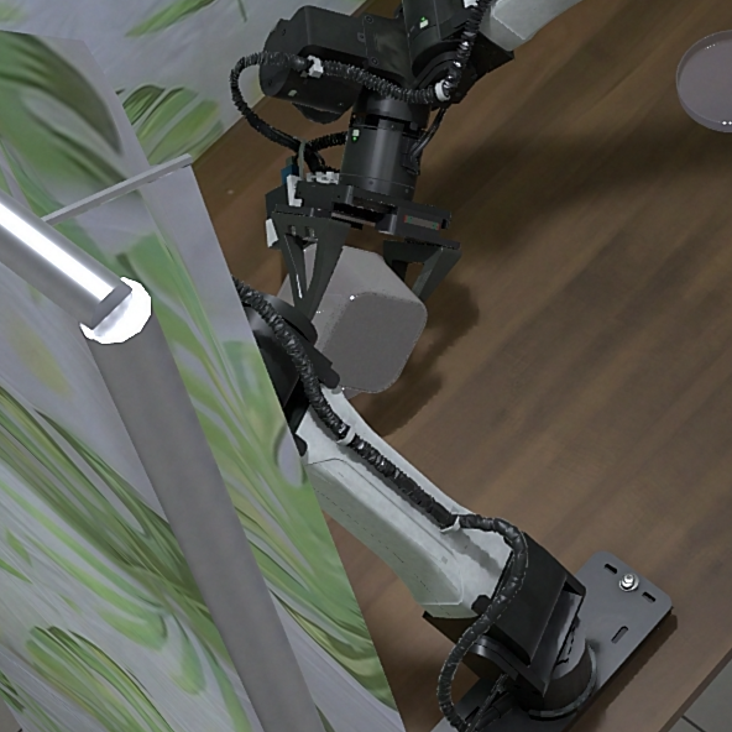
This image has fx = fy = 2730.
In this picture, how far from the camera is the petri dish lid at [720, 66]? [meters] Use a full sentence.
The petri dish lid at [720, 66] lies at roughly 2.17 metres from the camera.
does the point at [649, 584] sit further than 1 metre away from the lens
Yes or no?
Yes.
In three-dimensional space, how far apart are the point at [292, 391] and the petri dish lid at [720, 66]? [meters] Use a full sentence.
Taking depth into account, the point at [292, 391] and the petri dish lid at [720, 66] are 0.62 metres apart.
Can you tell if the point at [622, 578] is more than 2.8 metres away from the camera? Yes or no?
No.
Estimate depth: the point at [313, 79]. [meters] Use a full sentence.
The distance from the camera to the point at [313, 79] comes out to 1.94 metres.
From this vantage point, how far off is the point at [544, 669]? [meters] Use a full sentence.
Relative to the camera, the point at [544, 669] sits at a depth of 1.83 metres.
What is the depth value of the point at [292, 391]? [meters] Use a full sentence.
Measured from the camera, the point at [292, 391] is 1.71 metres away.
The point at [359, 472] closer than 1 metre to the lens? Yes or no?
No.
